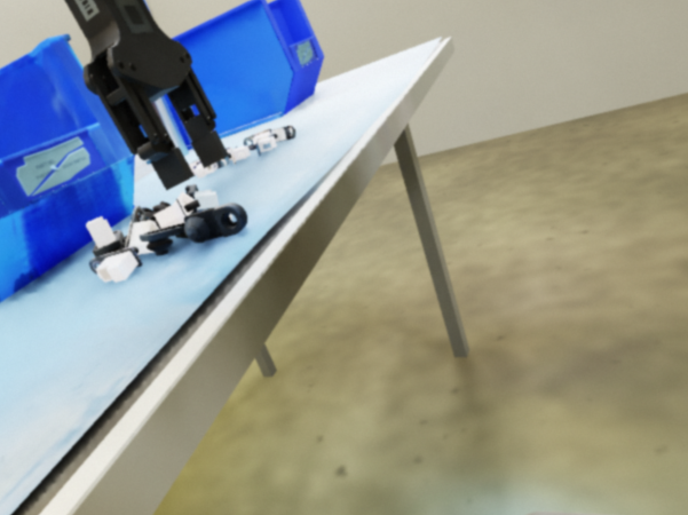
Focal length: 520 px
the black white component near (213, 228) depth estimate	0.350 meters.
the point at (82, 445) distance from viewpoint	0.179 meters.
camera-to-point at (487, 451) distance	1.186 meters.
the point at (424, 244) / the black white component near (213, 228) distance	1.083 meters.
